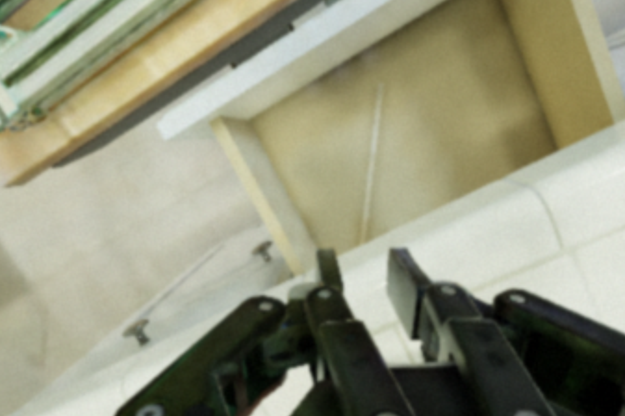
pixel (327, 117) separation from fingertips (inches): 11.1
